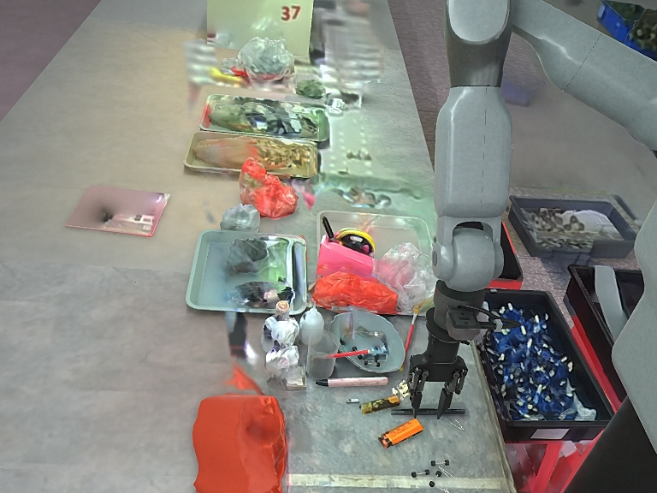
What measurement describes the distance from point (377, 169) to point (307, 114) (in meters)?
0.352

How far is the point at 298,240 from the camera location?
1431 millimetres

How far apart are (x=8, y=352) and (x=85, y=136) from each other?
780 mm

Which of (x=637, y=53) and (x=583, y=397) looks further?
(x=583, y=397)

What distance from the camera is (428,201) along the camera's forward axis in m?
1.657

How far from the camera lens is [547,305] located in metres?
1.723

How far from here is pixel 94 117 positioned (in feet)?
5.894

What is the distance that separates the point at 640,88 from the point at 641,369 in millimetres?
363

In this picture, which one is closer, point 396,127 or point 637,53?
point 637,53

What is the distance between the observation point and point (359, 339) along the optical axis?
1.235 meters

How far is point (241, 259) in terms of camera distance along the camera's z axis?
1.333 metres

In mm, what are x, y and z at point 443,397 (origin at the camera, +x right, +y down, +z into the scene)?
(193, 254, 1040)

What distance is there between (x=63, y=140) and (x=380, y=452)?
3.963 feet

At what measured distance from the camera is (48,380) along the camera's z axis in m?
1.079

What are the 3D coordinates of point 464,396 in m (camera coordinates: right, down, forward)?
(0.255, 0.281, 1.157)

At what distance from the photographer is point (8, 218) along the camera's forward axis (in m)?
1.402

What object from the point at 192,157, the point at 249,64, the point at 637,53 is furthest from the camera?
the point at 249,64
